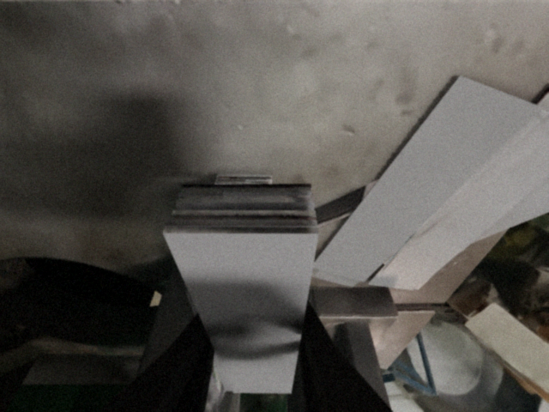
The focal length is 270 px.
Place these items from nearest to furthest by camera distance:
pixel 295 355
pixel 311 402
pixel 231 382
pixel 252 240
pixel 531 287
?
pixel 252 240, pixel 311 402, pixel 295 355, pixel 231 382, pixel 531 287

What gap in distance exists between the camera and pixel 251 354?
4.64 inches

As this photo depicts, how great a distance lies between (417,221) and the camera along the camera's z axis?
201 millimetres

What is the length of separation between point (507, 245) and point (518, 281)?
0.527ft

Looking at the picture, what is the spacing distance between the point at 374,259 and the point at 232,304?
0.180 meters

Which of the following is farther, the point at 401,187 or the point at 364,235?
the point at 364,235

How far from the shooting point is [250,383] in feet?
0.492

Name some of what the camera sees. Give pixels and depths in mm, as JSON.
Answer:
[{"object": "loose grey metal strips", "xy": [482, 203], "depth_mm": 194}]

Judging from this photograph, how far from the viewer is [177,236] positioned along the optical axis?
62mm

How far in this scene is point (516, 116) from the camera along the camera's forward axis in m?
0.147

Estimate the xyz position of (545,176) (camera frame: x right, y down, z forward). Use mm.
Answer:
(180, -20, 177)

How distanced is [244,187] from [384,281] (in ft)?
0.768

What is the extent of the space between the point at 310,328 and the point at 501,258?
5.244 ft

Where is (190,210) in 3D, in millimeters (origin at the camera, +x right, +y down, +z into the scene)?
(-21, 1, 67)

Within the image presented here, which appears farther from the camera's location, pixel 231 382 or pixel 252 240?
pixel 231 382

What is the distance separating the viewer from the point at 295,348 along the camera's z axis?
4.42 inches

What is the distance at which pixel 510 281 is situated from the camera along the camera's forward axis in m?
1.232

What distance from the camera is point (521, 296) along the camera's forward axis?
117.7 cm
